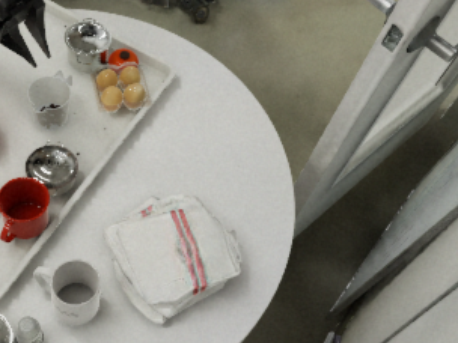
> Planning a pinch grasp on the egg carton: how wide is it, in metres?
0.1 m
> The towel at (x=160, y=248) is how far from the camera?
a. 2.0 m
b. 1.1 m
b.
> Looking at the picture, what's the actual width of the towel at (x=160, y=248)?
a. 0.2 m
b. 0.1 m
a.
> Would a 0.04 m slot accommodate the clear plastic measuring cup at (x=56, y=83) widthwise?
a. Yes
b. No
b.
